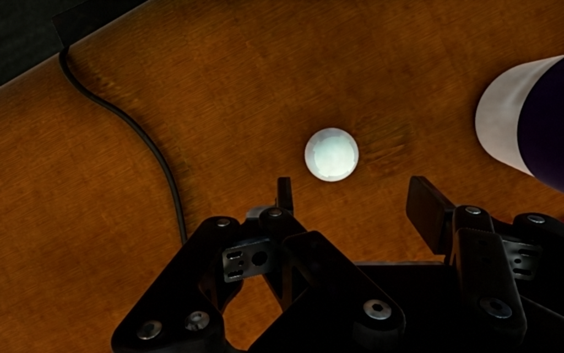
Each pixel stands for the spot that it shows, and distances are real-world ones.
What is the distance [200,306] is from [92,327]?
276 millimetres

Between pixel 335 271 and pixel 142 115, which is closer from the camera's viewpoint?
pixel 335 271

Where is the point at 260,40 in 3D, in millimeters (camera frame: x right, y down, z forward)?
(-16, -103, 254)

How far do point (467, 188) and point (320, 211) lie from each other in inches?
4.44

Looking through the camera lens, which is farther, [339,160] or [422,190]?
[339,160]

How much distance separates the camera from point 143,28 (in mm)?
274

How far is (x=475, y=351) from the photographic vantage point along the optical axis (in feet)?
0.227

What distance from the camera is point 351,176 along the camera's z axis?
0.847 feet

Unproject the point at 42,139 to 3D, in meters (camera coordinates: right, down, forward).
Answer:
(-0.198, -0.031, 0.277)

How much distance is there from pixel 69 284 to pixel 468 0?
14.98 inches

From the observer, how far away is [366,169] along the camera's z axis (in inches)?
10.10

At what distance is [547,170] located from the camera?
0.169m

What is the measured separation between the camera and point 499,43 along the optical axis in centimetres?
23.4

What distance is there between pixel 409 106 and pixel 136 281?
259mm

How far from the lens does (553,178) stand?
0.168 metres

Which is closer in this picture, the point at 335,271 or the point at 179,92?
the point at 335,271

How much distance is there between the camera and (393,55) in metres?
0.241
